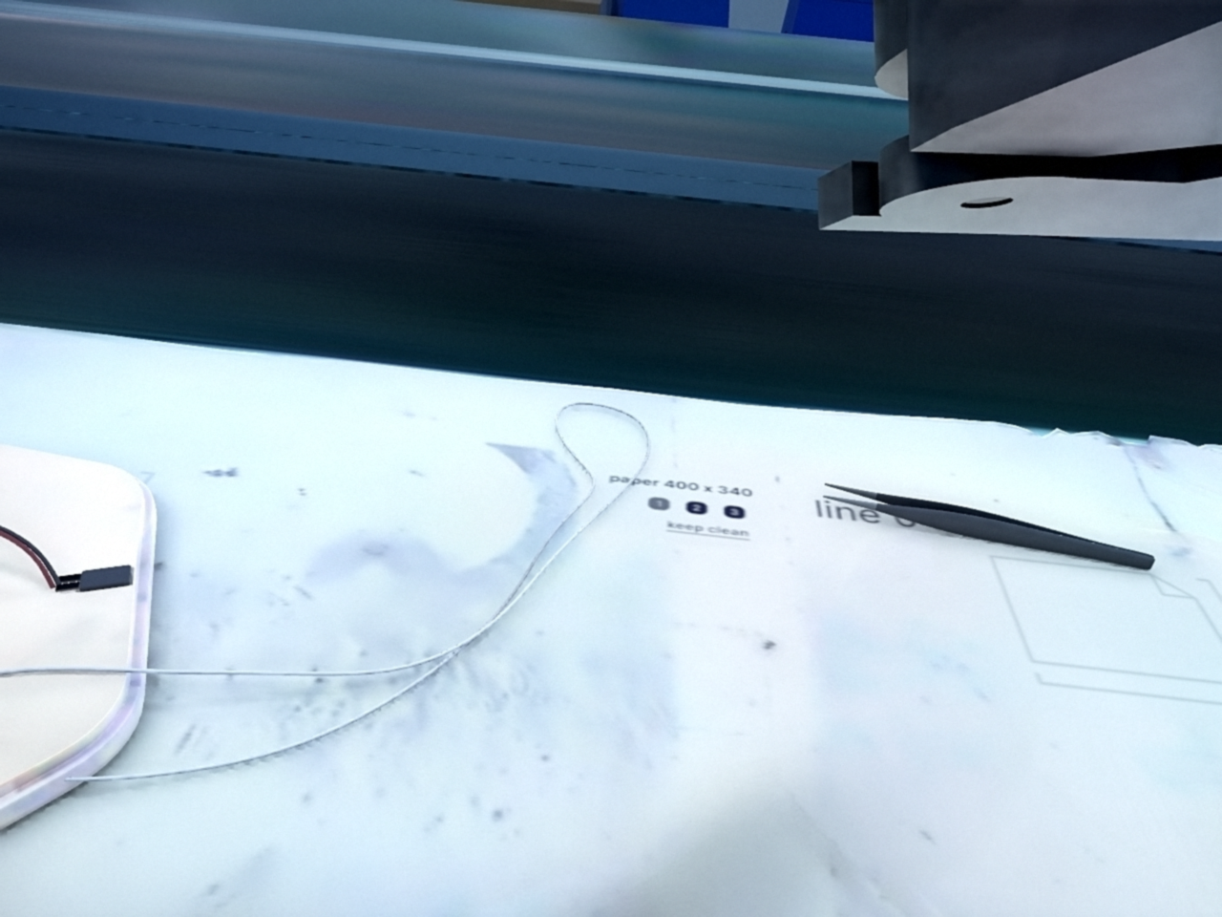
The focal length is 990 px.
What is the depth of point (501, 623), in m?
0.327
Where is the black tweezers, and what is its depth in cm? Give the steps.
Position in the image: (958, 519)
Edges: (877, 501), (1153, 564)
Size in pixels = sqrt((1153 - 877)^2 + (564 - 501)^2) = 283 px
True size ≈ 10.5 cm
Depth = focal length * true size / size in pixels = 990 * 10.5 / 283 = 36.7 cm
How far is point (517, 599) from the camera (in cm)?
33.2
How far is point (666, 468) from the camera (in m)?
0.414
